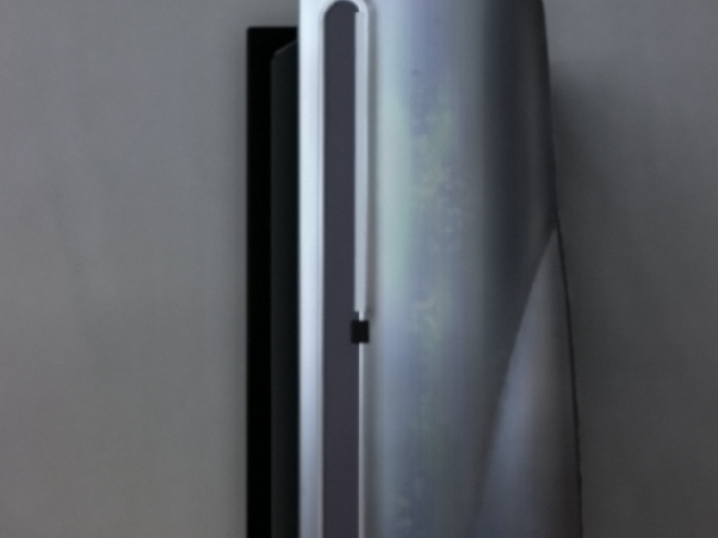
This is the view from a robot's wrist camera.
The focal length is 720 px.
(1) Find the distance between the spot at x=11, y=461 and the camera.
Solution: 0.150 m.
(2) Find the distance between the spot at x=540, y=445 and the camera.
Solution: 0.106 m.
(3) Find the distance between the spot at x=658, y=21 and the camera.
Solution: 0.158 m.
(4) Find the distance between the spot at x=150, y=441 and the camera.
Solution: 0.152 m.
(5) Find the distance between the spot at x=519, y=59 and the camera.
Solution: 0.109 m.
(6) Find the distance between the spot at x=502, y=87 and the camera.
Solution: 0.109 m.
